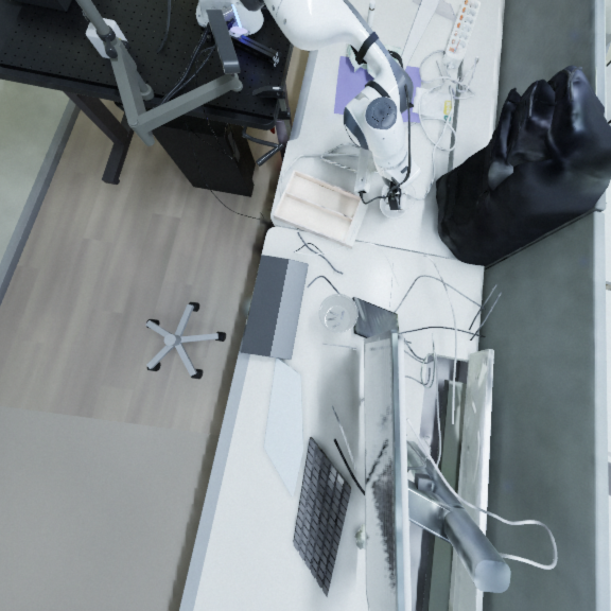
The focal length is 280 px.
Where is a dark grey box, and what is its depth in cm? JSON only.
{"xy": [271, 299], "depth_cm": 83.3}
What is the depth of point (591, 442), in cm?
49.9
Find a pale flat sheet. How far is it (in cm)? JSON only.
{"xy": [287, 434], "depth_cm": 80.9}
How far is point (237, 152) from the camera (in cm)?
138.4
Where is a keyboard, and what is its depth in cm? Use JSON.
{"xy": [331, 494], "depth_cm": 78.1}
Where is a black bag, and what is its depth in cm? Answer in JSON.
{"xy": [556, 120], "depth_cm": 56.8}
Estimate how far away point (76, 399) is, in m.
1.440
